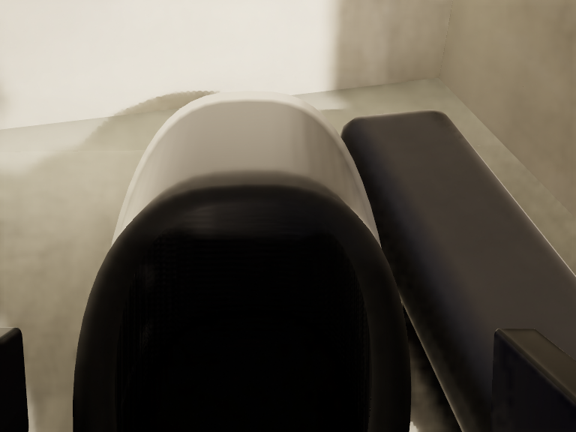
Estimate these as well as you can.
### Is the gripper more to the left than the spot at pixel [540, 13] is? (yes/no)
Yes

### Fingertips: closer than 21mm to the spot at pixel [143, 426]? (yes/no)
No

### How far is the spot at pixel [147, 343] displaced sideways from the gripper fingers? Reply in plain English.
Around 30mm left.

